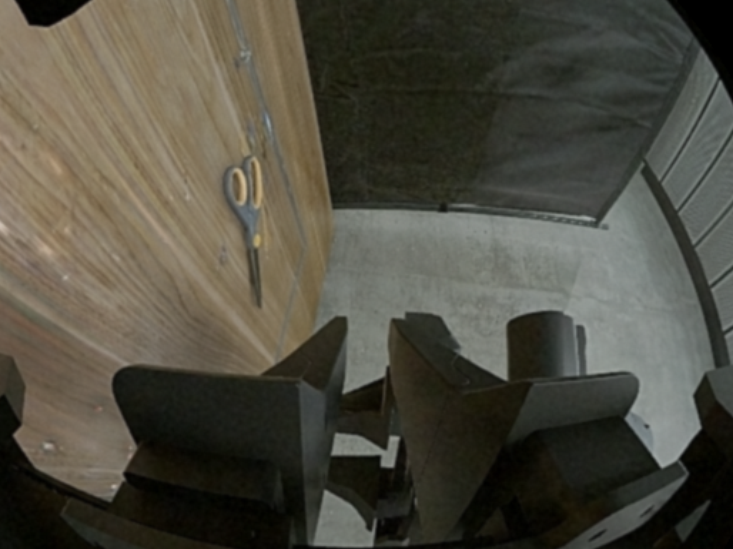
<question>Compute the lateral displacement of the scissors at pixel [247, 214] from the center of the fingertips. Report lengths in mm.</question>
<answer>Just about 123 mm to the left.</answer>
<question>sideways + vertical offset from gripper axis to the point at [127, 7]
Report lengths in mm.</question>
<answer>I'd say 163 mm to the left and 198 mm up.</answer>
<question>What move do the gripper fingers need, in their own frame, to reach the point at [372, 434]? Report lengths in mm.</question>
<answer>Go 10 mm to the right, 80 mm down and 26 mm forward.</answer>
<question>From the gripper's perspective, how far above or below its aim is the scissors at pixel [247, 214]? Report lengths in mm.</question>
<answer>Moving 3 mm up aligns it.</answer>
<question>Along the gripper frame's vertical axis, how far is the point at [188, 354] from where the gripper points? Report lengths in mm.</question>
<answer>Go 112 mm down.</answer>
